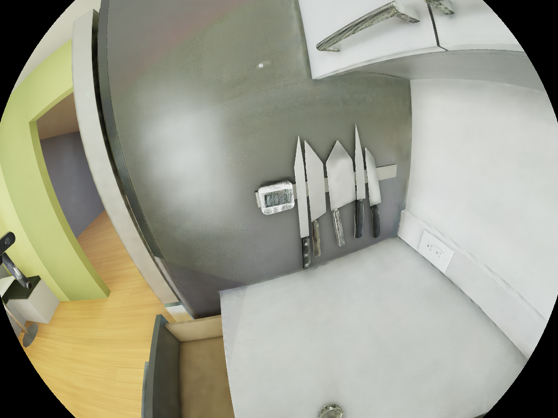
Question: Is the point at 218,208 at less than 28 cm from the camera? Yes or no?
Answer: no

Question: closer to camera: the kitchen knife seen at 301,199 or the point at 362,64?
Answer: point at 362,64

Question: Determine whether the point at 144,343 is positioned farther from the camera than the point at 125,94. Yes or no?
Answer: yes

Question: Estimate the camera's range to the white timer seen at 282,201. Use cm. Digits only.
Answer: 43.3

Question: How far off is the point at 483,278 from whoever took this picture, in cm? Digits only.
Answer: 29.0

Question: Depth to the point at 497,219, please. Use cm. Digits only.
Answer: 26.4

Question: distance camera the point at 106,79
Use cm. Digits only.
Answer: 24.5

